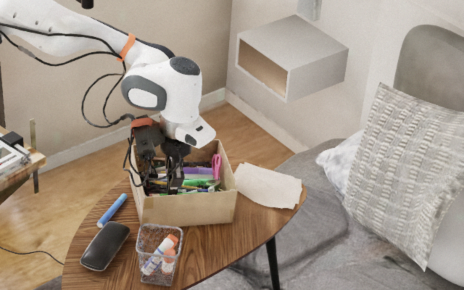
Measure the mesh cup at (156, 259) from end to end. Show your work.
Actual size ≈ 13.6 cm
Edge pixels: (153, 284), (161, 224)
Size in the image = √((161 - 153)² + (284 - 224)²) = 61 px
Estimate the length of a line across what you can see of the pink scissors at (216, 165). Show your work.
Actual size ≈ 6.5 cm
Edge pixels: (216, 154), (216, 179)
Size in the image = 179 - 154 = 25 px
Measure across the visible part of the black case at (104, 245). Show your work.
Actual size ≈ 6.3 cm
Edge pixels: (94, 238), (116, 253)
Size in the image = √((116 - 94)² + (253 - 238)²) = 27 px
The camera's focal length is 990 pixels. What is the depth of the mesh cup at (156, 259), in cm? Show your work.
Distance = focal length · actual size / size in the image = 990 · 13.6 / 61 = 220.7 cm
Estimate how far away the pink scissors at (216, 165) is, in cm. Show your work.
Distance = focal length · actual size / size in the image = 990 · 6.5 / 25 = 257.4 cm
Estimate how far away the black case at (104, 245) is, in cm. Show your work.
Distance = focal length · actual size / size in the image = 990 · 6.3 / 27 = 231.0 cm
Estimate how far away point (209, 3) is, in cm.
416.9
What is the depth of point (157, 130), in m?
2.277
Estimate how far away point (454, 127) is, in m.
2.803
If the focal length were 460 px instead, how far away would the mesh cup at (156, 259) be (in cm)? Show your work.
Distance = focal length · actual size / size in the image = 460 · 13.6 / 61 = 102.6 cm
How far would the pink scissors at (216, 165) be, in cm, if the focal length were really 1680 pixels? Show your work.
Distance = focal length · actual size / size in the image = 1680 · 6.5 / 25 = 436.8 cm
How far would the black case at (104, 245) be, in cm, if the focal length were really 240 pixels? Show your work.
Distance = focal length · actual size / size in the image = 240 · 6.3 / 27 = 56.0 cm
